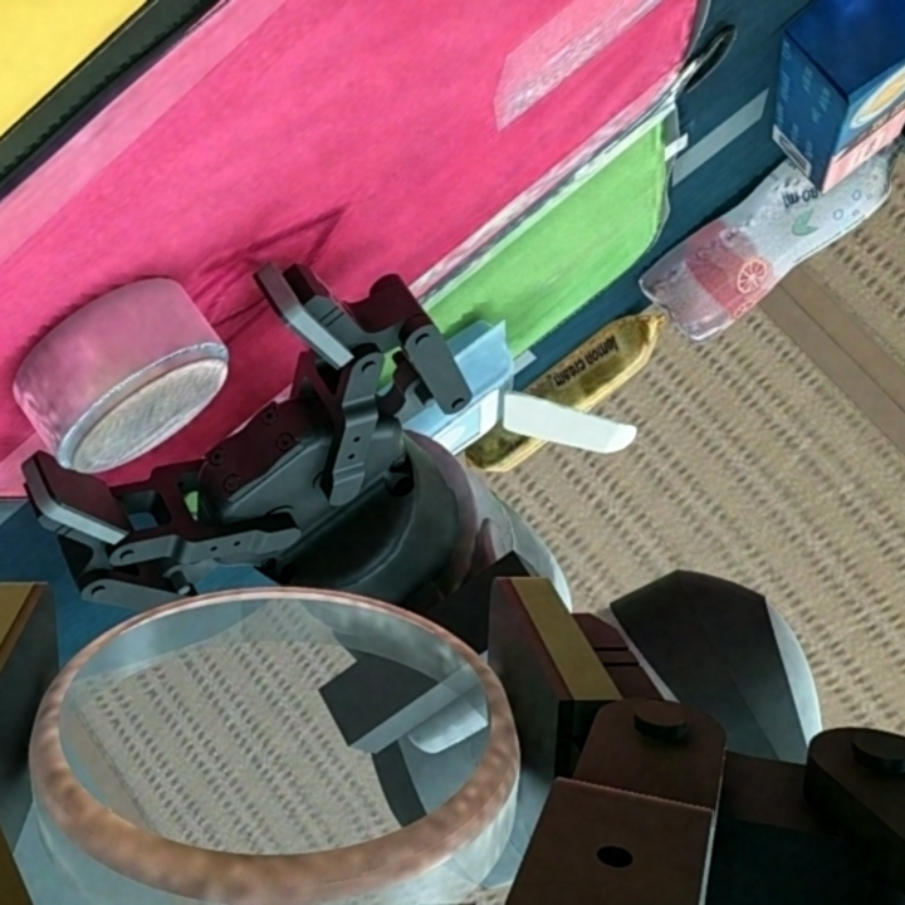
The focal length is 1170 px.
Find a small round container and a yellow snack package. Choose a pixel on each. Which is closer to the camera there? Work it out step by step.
Small round container: pixel (106, 397), depth: about 31.0 cm
Yellow snack package: pixel (578, 387), depth: about 95.4 cm
Compare the depths: 31.0 < 95.4
Closer to the camera: small round container
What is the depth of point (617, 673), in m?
0.133
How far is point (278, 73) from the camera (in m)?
0.275
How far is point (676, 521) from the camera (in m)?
1.294
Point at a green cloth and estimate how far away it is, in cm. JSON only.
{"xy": [571, 262], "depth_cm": 65.1}
